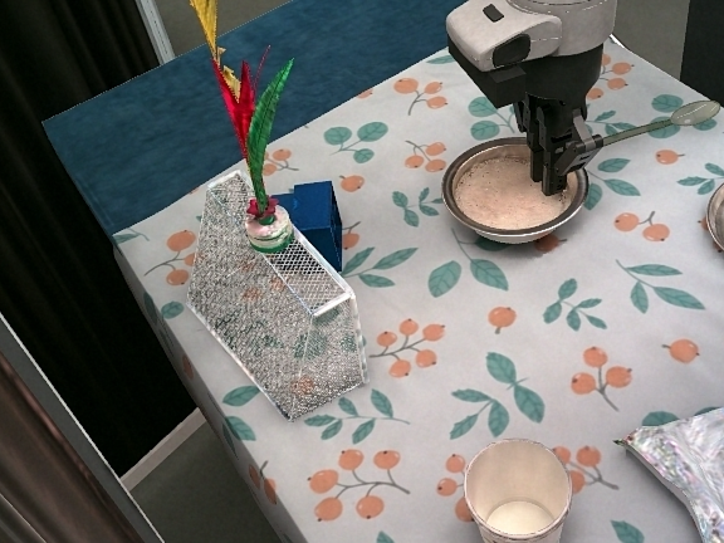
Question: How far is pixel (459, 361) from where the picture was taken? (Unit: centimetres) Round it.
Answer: It's about 79 cm away.

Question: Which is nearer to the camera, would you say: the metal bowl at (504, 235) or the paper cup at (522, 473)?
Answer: The nearer one is the paper cup.

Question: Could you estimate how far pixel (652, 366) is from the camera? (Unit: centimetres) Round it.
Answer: Its depth is about 76 cm.

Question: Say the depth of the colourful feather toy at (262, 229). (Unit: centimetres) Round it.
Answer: Close to 74 cm.

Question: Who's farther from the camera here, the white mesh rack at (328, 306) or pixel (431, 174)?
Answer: My answer is pixel (431, 174).

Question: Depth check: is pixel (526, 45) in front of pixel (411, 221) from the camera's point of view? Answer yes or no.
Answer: Yes.

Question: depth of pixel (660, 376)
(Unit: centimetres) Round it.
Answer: I'd estimate 75 cm.

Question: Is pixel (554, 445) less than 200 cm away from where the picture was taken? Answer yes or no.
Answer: Yes.

